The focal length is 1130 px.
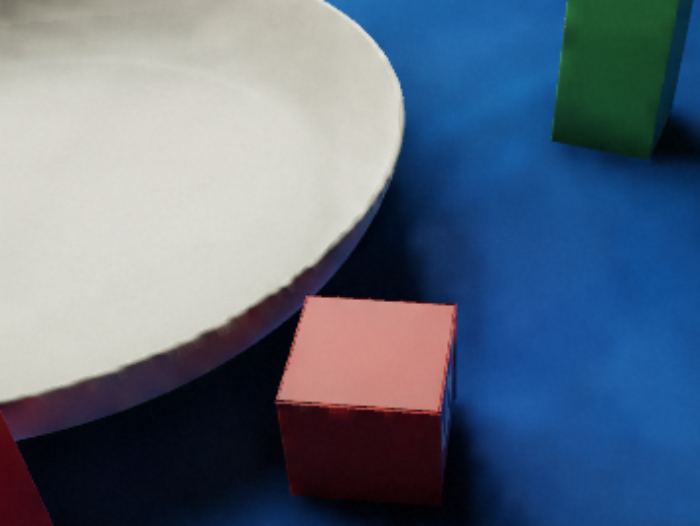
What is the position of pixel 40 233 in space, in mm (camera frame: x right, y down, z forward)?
(-77, -7, 289)

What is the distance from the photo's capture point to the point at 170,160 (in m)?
0.312

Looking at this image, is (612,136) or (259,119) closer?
(612,136)

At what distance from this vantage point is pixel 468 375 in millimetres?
245

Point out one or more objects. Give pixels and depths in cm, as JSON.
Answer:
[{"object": "red cube", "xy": [353, 381], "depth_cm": 20.8}, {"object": "green block", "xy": [637, 81], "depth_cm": 29.3}]

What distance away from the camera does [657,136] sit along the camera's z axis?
30.9 cm

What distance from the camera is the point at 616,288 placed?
0.264 metres

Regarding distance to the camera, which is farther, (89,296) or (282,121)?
(282,121)

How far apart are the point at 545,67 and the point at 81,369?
17.4 cm

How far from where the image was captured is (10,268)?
0.915 ft

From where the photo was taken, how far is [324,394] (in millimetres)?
206

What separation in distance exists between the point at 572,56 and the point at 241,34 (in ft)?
0.346

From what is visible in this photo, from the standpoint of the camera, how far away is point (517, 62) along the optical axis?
13.80 inches

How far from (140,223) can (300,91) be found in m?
0.069

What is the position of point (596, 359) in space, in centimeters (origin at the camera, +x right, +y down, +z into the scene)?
(5.5, 2.1, 24.6)

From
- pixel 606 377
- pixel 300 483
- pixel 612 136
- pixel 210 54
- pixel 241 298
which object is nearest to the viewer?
pixel 300 483

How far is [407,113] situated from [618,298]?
0.322ft

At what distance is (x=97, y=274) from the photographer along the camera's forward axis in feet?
0.902
